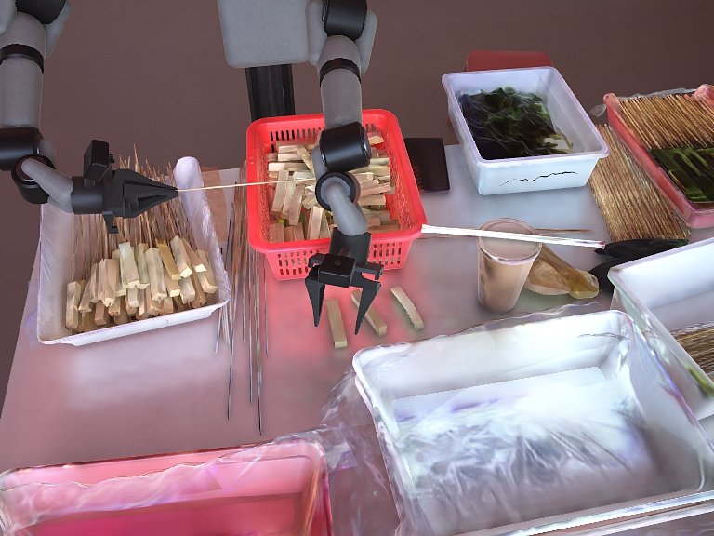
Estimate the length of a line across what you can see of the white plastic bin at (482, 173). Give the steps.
True size ≈ 25.3 cm
Opposite edges: (456, 135), (592, 122)
Size in pixels = √((592 − 456)² + (135 − 122)²) = 137 px
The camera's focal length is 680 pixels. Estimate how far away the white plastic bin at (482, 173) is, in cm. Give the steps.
Distance = focal length × true size ÷ size in pixels = 680 × 25.3 ÷ 137 = 125.6 cm
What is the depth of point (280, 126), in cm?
124.8
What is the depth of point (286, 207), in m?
1.149
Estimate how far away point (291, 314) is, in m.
1.050
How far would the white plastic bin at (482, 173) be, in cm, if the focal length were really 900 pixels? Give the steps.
Distance = focal length × true size ÷ size in pixels = 900 × 25.3 ÷ 137 = 166.2 cm
